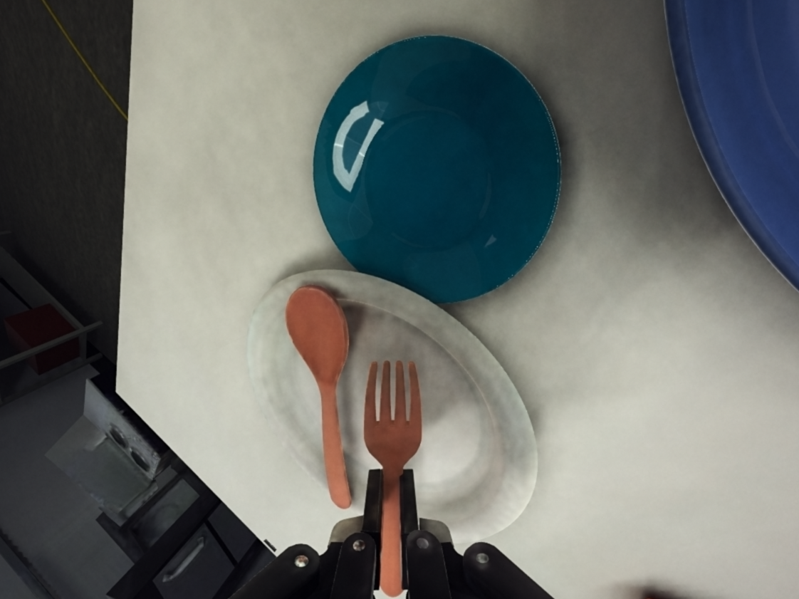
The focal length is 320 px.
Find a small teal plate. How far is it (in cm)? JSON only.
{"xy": [453, 224], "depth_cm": 13.1}
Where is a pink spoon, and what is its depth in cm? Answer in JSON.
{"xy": [320, 354], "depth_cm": 16.8}
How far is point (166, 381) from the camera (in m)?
0.307
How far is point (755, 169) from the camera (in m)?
0.078
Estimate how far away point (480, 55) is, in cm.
9.9
